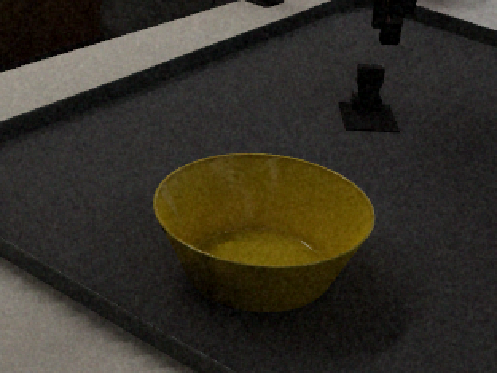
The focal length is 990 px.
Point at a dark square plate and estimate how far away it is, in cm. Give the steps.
Position in the image: (365, 107)
Edge pixels: (339, 107), (382, 97)
Span in pixels = sqrt((382 - 339)^2 + (107 - 97)^2) = 44 px
Physical span: about 5.0 cm
Depth = focal length * physical span / span in pixels = 990 * 5.0 / 44 = 112.5 cm
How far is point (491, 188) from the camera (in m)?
0.994
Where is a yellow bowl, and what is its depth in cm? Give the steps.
Position in the image: (301, 243)
Edge pixels: (166, 232), (370, 232)
Span in pixels = 370 - 166 = 204 px
Physical span: about 16.3 cm
Depth = focal length * physical span / span in pixels = 990 * 16.3 / 204 = 79.1 cm
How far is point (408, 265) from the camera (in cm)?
85.5
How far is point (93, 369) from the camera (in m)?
0.703
